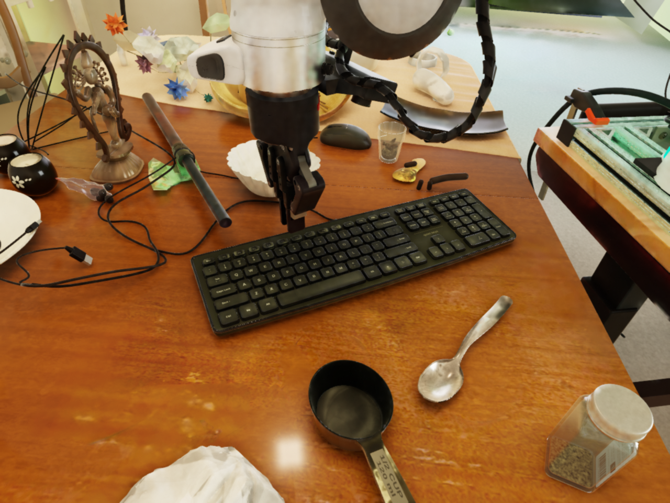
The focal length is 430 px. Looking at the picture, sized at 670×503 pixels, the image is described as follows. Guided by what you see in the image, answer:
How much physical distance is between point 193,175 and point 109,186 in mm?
148

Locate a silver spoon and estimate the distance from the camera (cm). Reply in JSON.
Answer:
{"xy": [433, 381], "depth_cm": 46.1}

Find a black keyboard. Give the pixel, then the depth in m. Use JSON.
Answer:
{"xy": [278, 263], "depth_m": 0.564}

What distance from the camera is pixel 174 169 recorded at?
0.764 metres

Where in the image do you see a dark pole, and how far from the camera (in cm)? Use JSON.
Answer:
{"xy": [179, 151], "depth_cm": 71.6}

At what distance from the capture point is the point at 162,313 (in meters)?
0.524

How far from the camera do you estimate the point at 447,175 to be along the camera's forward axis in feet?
2.401

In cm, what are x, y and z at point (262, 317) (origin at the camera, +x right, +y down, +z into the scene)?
(-8.5, 7.7, 50.7)

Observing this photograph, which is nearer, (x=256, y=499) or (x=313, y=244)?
(x=256, y=499)

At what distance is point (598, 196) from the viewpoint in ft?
2.385

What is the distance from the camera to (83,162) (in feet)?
2.545

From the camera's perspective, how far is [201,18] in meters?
1.494

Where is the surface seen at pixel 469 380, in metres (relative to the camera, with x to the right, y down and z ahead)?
(0.146, 0.140, 0.471)

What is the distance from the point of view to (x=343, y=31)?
306mm

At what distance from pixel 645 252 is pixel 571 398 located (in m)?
0.332

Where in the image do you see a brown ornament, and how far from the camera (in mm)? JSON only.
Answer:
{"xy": [125, 170], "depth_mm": 727}

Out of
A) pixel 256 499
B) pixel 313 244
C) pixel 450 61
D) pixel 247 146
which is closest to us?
pixel 256 499

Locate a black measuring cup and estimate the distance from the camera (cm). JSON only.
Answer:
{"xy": [357, 419], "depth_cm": 43.0}

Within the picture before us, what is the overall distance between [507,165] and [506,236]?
0.246 m

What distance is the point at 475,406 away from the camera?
448 mm

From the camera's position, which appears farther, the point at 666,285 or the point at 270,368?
the point at 666,285

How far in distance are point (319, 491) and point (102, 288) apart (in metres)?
0.368

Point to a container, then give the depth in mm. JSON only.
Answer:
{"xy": [579, 456], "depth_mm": 358}
